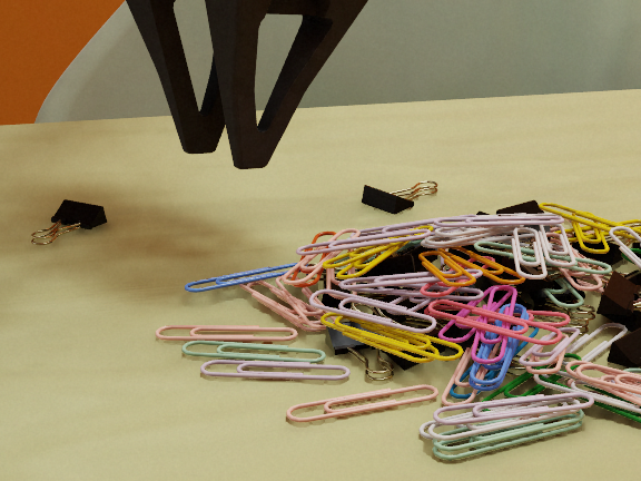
**Question:** Tell me the distance from the viewpoint to the surface at (79, 197).
**Answer:** 0.657 metres

**Question:** quick q: the surface at (370, 255) farther from cam than the binder clip at (89, 218)?
**Answer:** nope

**Question:** For this image, is the surface at (257, 159) less than 0.2 metres away from the camera?
**Answer:** nope

**Question:** Depth to the surface at (96, 419), please.
**Answer:** 0.466 metres

